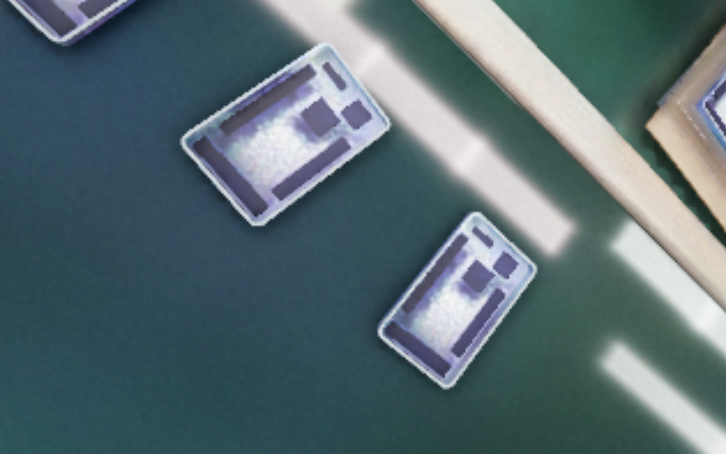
Point (547,21) has a depth from the camera of 0.325 m.
The camera sees point (280,434) at a depth of 0.333 m.
The distance of point (512,65) from point (694,335) is about 0.268 m.
Relative to the camera, point (632,134) sits at a depth of 0.341 m.
The camera is separated from point (512,65) by 0.321 m.
Taking depth into account, point (547,21) and point (79,270) are 0.321 m apart.
